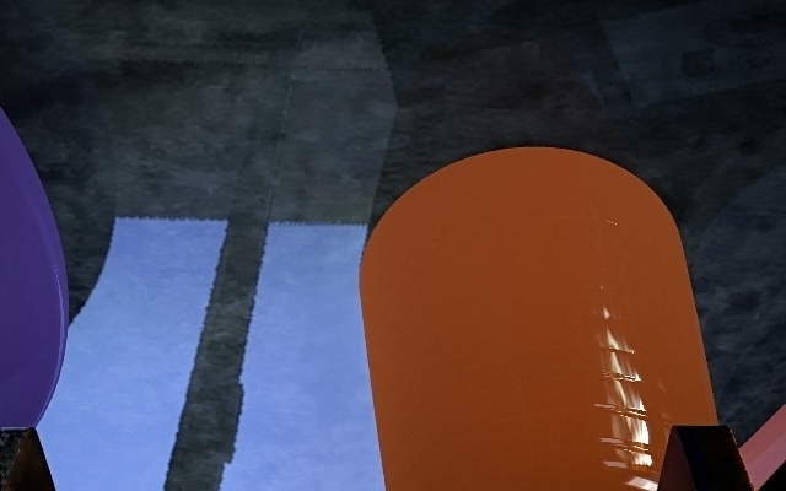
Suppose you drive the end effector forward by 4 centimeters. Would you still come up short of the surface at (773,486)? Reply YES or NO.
YES
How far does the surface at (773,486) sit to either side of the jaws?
right: 11.3 centimeters
